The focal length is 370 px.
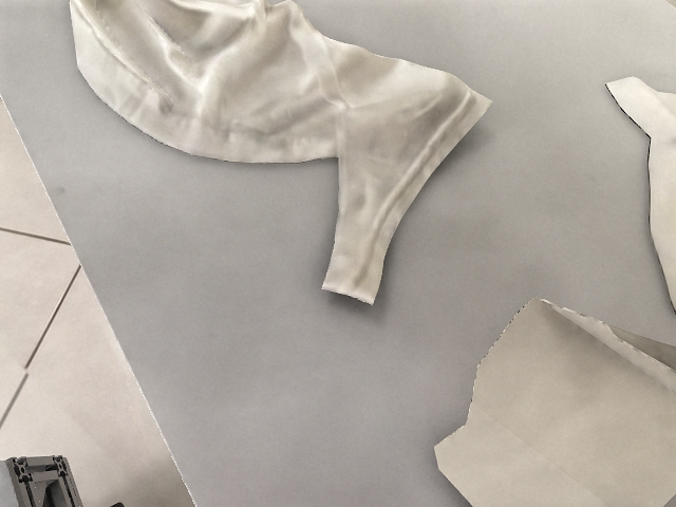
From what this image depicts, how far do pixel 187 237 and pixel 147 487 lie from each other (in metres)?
0.758

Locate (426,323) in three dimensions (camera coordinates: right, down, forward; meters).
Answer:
(0.044, 0.035, 0.185)

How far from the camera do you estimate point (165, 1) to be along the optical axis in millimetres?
226

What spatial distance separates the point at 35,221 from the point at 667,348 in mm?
1164

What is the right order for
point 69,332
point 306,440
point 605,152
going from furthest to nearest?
point 69,332 → point 605,152 → point 306,440

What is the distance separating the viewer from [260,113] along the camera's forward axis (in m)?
0.211

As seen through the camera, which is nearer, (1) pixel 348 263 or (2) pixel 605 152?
(1) pixel 348 263

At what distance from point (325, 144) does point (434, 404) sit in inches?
5.94

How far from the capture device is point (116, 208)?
0.184 metres

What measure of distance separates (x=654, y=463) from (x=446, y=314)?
9.1cm

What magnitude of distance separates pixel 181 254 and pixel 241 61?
13.3cm

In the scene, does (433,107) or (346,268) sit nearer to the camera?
(346,268)

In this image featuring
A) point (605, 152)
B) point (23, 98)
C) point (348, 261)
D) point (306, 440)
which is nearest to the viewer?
point (306, 440)

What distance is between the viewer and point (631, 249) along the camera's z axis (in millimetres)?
231

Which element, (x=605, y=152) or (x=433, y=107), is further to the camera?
(x=605, y=152)

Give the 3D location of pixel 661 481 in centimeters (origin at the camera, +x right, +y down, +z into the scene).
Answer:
(10.9, 7.6, 12.5)

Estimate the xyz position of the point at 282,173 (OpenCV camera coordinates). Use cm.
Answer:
(-3.1, -4.5, 21.1)

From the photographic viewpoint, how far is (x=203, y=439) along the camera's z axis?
0.146 meters

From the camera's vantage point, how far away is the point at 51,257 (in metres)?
0.880

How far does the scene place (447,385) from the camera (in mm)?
172

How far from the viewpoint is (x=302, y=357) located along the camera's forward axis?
16.7 centimetres

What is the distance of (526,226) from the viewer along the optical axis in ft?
0.737

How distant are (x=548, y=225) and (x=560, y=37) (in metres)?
0.215
